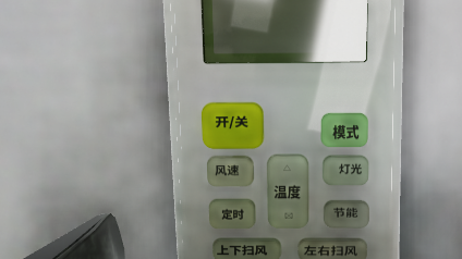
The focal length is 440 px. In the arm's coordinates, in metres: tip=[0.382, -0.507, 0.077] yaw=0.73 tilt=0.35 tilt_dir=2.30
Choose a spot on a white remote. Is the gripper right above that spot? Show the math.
White remote: at (281, 147)
Going straight down, the gripper lands at: (293, 225)
Error right in the picture ≈ -0.002 m
Error up in the picture ≈ 0.018 m
Picture right, in the arm's axes = (cos(yaw), sin(yaw)) = (cos(0.73), sin(0.73)) = (0.745, 0.667)
Picture up, in the arm's axes = (-sin(yaw), cos(yaw)) = (-0.667, 0.745)
Move = error right × picture right + error up × picture up = -0.002 × (0.745, 0.667) + 0.018 × (-0.667, 0.745) = (-0.013, 0.012) m
Goal = tip + move = (0.382, -0.507) + (-0.013, 0.012) = (0.369, -0.495) m
Distance to move = √((-0.013)² + 0.012²) = 0.018 m
Lined up (within 0.02 m)? 0.018 < 0.02, so yes
